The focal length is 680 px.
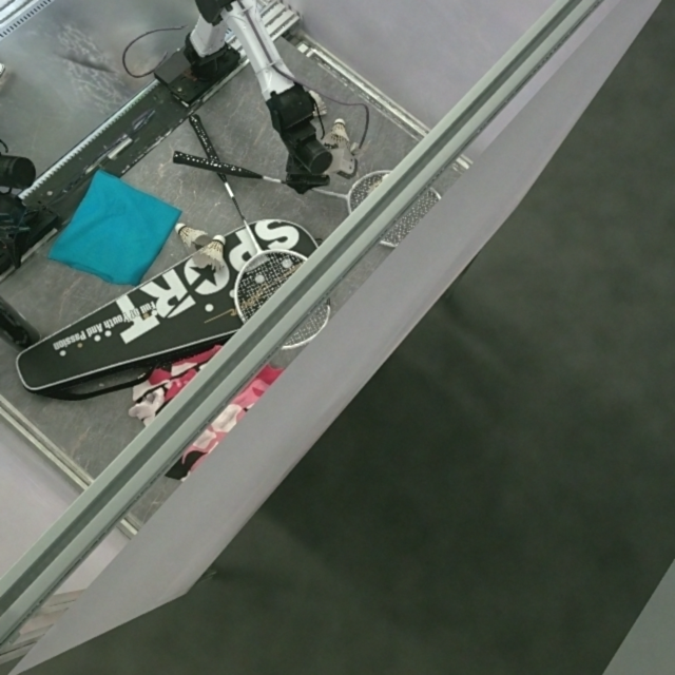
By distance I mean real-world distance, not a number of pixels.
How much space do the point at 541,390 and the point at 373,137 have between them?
3.677ft

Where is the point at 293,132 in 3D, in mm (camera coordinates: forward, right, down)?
(1374, -88, -413)

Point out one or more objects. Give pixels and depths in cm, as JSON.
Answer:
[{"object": "teal cloth", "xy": [109, 237], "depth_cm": 157.0}, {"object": "white shuttlecock", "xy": [180, 229], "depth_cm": 157.0}, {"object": "black badminton racket bag", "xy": [176, 313], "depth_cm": 149.2}]

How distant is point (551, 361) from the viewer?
2.392 m

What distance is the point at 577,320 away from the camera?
8.027ft

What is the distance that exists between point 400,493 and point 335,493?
0.209 m

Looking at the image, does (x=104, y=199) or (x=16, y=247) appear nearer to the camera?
(x=16, y=247)

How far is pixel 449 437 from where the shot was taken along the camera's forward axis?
228.1 cm

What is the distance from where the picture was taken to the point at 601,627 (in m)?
2.142

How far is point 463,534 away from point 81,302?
4.522ft

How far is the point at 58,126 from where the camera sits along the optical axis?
1650 millimetres

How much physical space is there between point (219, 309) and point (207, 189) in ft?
1.071

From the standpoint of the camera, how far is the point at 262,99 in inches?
67.82

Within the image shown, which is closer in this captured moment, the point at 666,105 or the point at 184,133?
the point at 184,133

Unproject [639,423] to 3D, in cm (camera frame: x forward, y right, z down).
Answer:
(235.1, 104.1, 29.6)

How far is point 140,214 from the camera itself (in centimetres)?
158.7

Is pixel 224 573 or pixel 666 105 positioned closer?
pixel 224 573

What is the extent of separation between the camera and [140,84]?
170.3 centimetres
